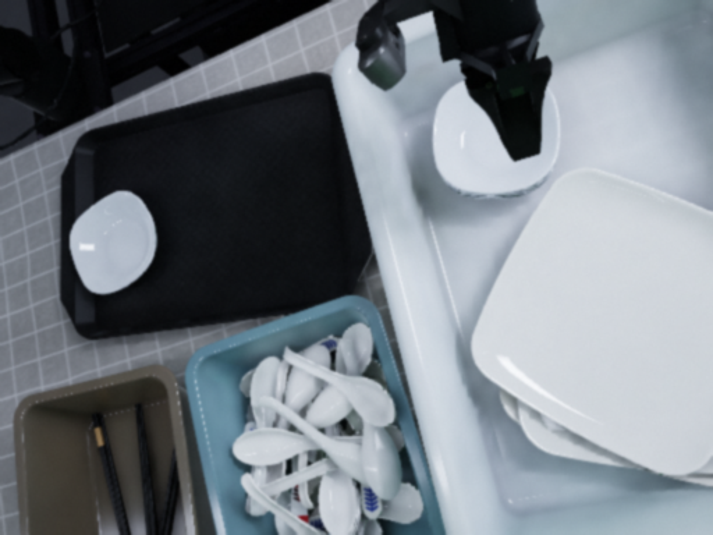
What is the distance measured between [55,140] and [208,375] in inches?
18.44

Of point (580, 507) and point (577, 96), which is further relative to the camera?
point (577, 96)

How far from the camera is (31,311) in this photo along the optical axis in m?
0.832

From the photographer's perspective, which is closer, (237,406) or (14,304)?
(237,406)

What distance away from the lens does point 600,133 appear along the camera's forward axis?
2.043 feet

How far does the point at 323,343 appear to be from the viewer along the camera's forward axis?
65.6cm

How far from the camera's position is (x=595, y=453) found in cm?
55.2

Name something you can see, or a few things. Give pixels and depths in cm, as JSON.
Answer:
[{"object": "white dish", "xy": [121, 229], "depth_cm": 79.5}, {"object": "black chopstick", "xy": [173, 512], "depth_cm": 70.5}, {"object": "spoon", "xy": [379, 454], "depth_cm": 57.7}]

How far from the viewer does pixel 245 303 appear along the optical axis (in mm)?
725

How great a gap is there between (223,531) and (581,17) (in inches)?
24.29

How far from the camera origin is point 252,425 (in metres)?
0.661

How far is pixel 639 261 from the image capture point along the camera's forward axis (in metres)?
0.565

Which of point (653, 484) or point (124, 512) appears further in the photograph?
point (124, 512)

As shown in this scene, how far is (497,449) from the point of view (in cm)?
60.6

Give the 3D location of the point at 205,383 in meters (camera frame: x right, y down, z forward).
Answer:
(-0.163, 0.126, 0.641)

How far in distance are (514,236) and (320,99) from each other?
0.293m

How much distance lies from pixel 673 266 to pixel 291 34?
53.1cm

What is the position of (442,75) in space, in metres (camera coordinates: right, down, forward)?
(0.089, -0.200, 0.620)
